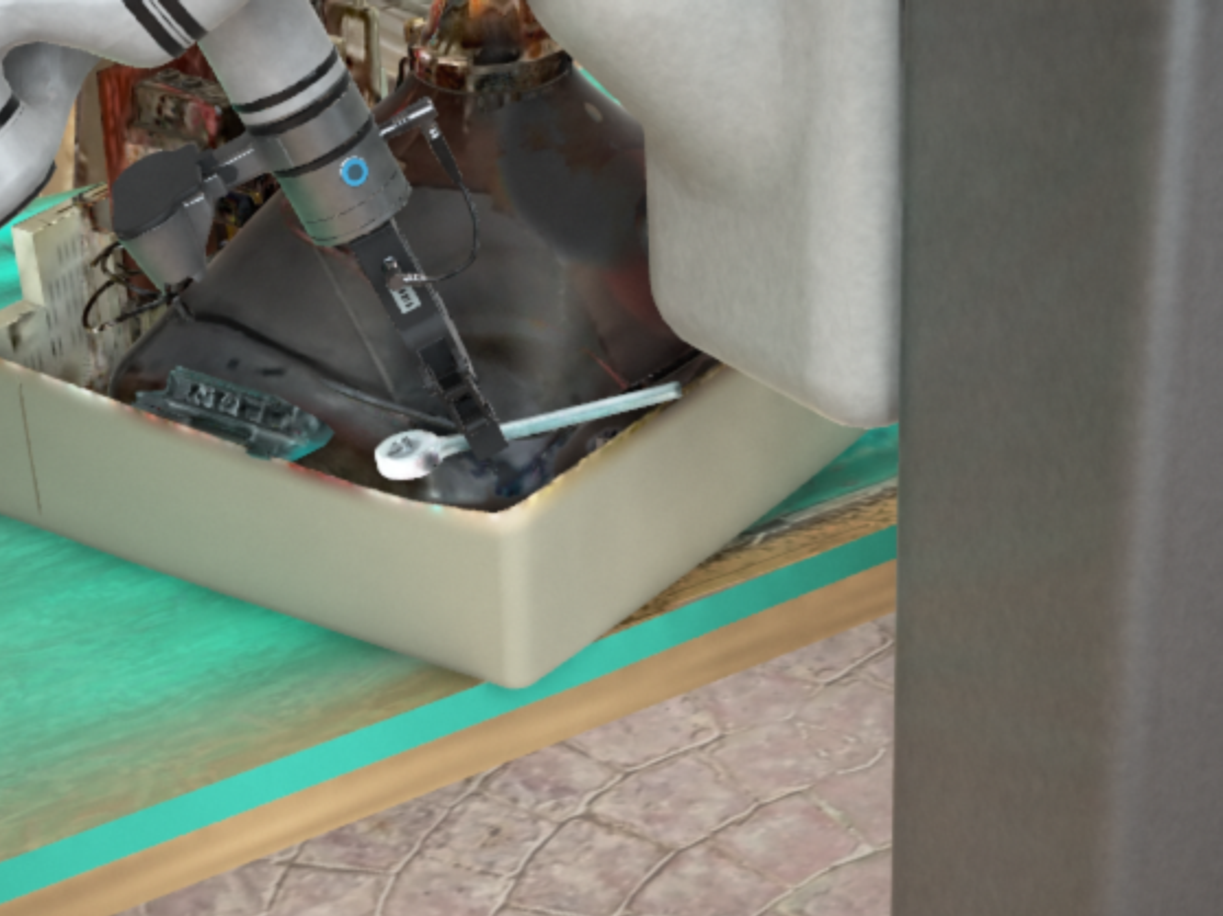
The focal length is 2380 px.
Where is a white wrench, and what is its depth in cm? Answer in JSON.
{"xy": [430, 448], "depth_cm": 124.5}
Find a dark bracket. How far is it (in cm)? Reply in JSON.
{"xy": [283, 424], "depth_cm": 130.7}
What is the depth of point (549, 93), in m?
1.383
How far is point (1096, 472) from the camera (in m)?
0.950
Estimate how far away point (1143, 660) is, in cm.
97.3
